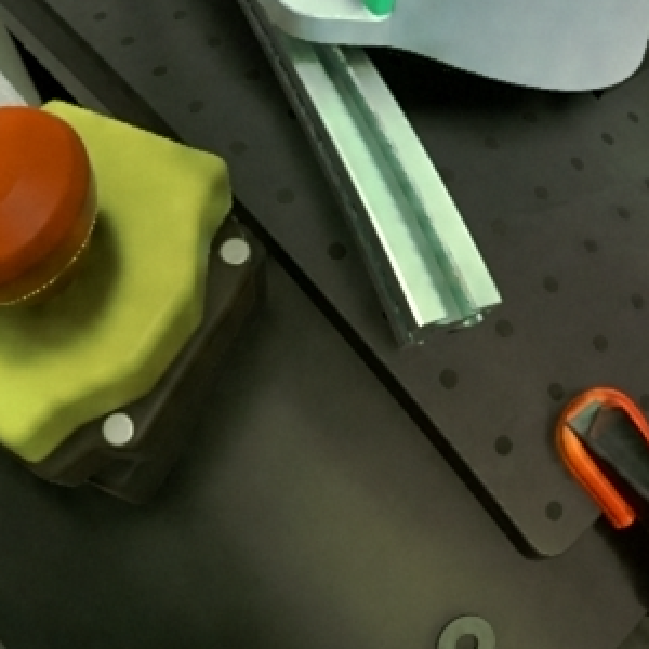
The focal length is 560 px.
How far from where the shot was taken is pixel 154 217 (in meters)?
0.115

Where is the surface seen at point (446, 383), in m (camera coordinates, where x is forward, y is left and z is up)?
(0.159, -0.036, -0.017)

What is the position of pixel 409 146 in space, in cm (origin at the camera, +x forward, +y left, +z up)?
(15.6, -2.5, 5.2)

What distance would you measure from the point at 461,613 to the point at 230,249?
0.402 feet

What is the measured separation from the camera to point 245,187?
0.579 ft

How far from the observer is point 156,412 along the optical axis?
0.114 m

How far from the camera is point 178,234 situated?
11.4cm

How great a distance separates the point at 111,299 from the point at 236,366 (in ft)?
0.214

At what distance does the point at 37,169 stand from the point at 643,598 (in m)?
0.209

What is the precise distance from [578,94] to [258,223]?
0.151m

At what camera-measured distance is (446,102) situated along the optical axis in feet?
0.649

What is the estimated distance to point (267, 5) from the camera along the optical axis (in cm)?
15.4

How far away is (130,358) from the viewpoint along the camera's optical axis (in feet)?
0.342

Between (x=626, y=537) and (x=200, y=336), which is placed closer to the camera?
(x=200, y=336)

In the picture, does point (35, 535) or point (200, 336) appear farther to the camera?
point (35, 535)

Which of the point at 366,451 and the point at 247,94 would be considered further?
the point at 247,94

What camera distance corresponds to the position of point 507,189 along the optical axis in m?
0.186
